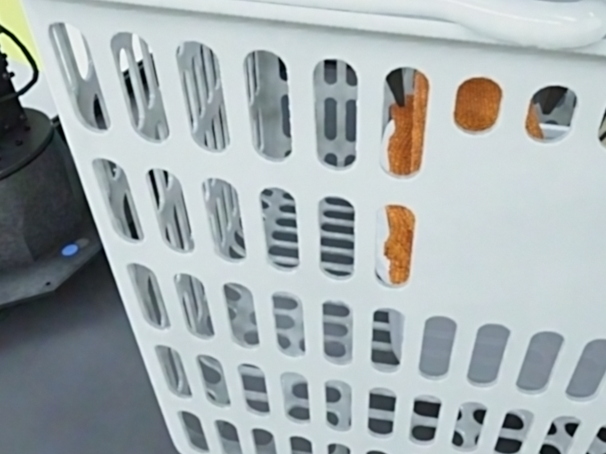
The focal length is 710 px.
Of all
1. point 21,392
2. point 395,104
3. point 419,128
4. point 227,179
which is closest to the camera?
point 227,179

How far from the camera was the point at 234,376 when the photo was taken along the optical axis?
0.833 ft

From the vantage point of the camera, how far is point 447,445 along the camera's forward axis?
0.262 metres

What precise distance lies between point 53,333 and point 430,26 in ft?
1.479

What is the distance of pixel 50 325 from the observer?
521 millimetres

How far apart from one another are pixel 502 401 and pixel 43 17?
7.13 inches

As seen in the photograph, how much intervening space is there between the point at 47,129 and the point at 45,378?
7.23 inches

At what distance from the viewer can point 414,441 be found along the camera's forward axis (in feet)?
0.869

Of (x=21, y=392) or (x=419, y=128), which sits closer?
(x=419, y=128)

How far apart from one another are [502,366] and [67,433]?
1.022 ft

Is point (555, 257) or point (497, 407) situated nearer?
point (555, 257)

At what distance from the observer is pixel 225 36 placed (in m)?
0.157

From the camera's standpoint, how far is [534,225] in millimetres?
182

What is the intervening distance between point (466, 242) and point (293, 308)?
0.320 metres

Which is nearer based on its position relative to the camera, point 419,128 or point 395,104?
point 419,128

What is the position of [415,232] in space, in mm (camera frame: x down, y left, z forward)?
(1, -30, 190)

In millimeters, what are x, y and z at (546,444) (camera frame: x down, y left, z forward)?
(116, -131, 393)

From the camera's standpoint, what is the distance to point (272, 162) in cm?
18.0

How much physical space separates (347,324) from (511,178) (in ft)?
0.752

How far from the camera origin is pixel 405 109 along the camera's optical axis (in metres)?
0.391

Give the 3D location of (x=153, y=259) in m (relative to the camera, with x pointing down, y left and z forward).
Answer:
(0.010, 0.046, 0.217)

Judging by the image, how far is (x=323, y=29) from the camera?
0.497 feet

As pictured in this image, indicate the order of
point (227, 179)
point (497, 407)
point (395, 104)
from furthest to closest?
point (395, 104) > point (497, 407) > point (227, 179)
